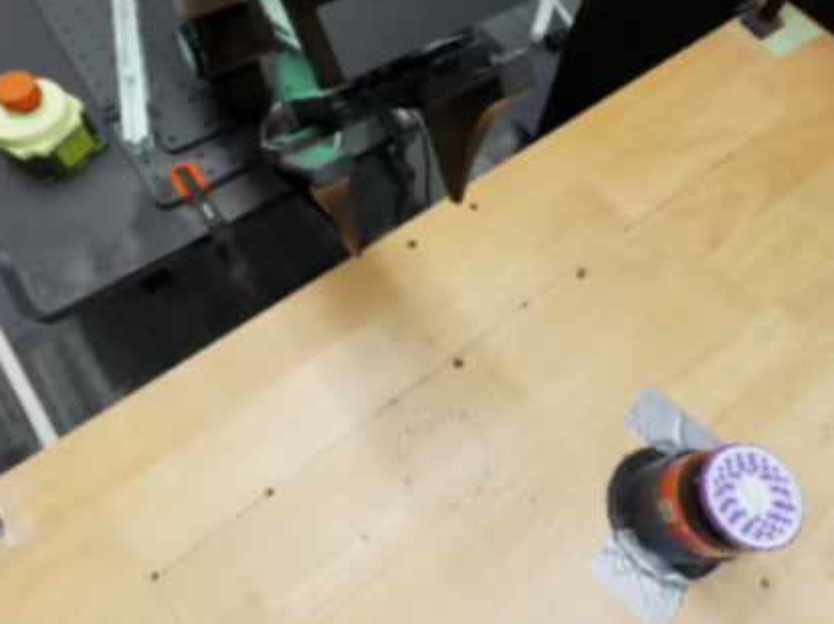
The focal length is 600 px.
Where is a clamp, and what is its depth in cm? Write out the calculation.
Pixel: (190, 176)
Opposite edges: (177, 163), (256, 294)
Apparent size = √((256 - 177)² + (294 - 163)²) = 153 px
Physical size ≈ 16.5 cm
Distance = focal length · physical size / apparent size = 600 · 16.5 / 153 = 64.7 cm
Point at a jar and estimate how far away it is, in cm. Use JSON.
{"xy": [689, 532], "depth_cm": 41.9}
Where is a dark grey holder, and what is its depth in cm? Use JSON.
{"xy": [639, 503], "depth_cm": 48.1}
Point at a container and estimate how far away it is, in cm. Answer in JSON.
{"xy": [35, 118], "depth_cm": 59.6}
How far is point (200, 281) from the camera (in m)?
1.51
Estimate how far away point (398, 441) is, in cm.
52.8
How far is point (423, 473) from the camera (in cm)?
51.7
